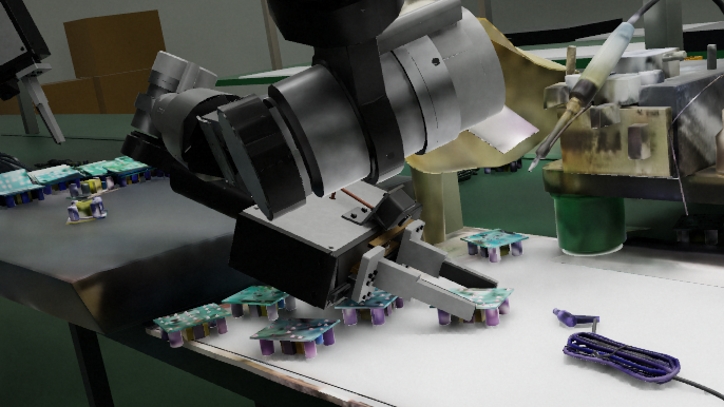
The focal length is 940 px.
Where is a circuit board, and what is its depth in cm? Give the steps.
Pixel: (175, 324)
Endpoints: (160, 335), (229, 315)
Apparent size = sqrt((229 - 160)^2 + (335 - 315)^2) = 72 px
Real size ≈ 6.1 cm
Distance from the camera = focal length * real size / apparent size = 940 * 6.1 / 72 = 79.6 cm
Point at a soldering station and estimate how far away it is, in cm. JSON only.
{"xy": [663, 110], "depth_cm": 69.2}
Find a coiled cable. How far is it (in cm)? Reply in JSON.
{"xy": [613, 352], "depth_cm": 57.6}
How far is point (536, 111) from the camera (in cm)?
80.7
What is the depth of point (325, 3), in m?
0.409
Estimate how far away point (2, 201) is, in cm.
116.8
